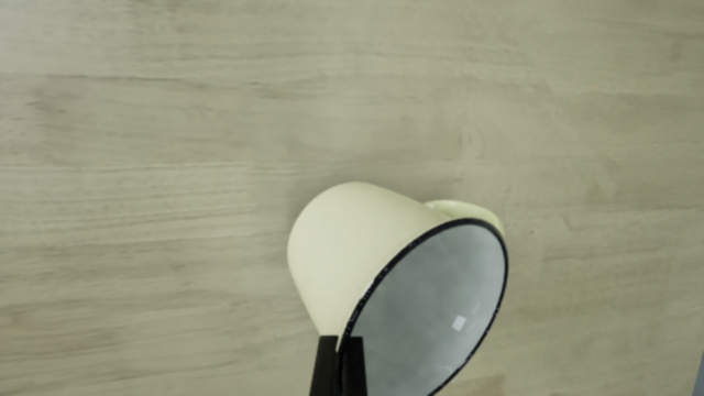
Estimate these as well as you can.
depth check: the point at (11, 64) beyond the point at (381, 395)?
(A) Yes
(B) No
(A)
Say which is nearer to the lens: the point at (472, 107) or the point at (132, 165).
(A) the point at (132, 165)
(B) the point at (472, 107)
(A)
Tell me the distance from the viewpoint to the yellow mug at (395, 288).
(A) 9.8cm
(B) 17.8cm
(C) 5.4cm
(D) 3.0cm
(B)
